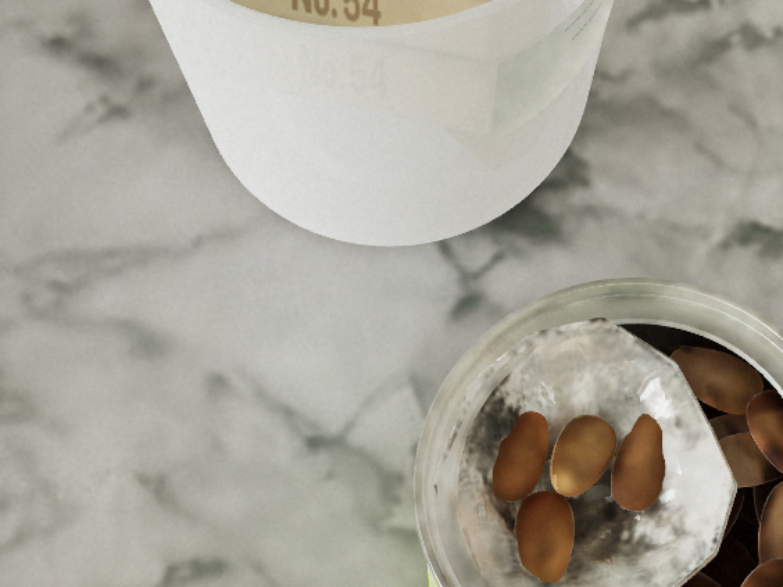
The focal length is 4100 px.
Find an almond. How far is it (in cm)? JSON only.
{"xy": [632, 478], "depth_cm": 80.7}
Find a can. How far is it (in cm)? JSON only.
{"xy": [735, 325], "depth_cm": 81.2}
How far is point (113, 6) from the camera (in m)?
0.899
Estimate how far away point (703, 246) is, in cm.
88.0
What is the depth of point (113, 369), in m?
0.865
